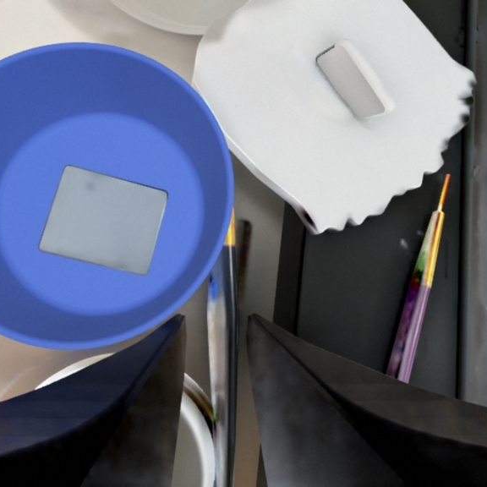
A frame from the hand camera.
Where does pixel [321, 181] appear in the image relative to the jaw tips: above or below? above
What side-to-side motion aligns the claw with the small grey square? left: 3.9 cm
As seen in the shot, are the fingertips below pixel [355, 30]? yes
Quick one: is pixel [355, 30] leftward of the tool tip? no
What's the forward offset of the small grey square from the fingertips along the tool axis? about 3.1 cm
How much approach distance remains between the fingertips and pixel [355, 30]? about 6.2 cm
